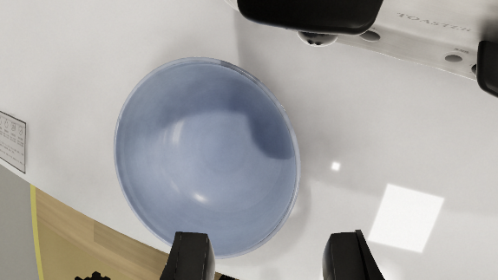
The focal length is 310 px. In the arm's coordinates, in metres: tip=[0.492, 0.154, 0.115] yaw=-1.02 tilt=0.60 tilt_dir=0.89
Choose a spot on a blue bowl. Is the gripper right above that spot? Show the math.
Blue bowl: pixel (207, 157)
Going straight down, the gripper lands at: (291, 197)
Gap right in the picture: about -0.075 m
Gap up in the picture: about 0.010 m
Picture right, in the arm's axes = (cos(yaw), sin(yaw)) = (cos(-1.02), sin(-1.02)) = (0.523, -0.852)
Picture up, in the arm's axes = (-sin(yaw), cos(yaw)) = (0.852, 0.523)
Move = gap right * picture right + gap up * picture up = -0.075 * (0.523, -0.852) + 0.010 * (0.852, 0.523) = (-0.031, 0.069) m
Goal = tip + move = (0.492, 0.154) + (-0.031, 0.069) = (0.461, 0.223) m
Length of the move = sqrt((-0.031)^2 + 0.069^2) = 0.076 m
Lined up (within 0.02 m)? 0.076 >= 0.02, so no
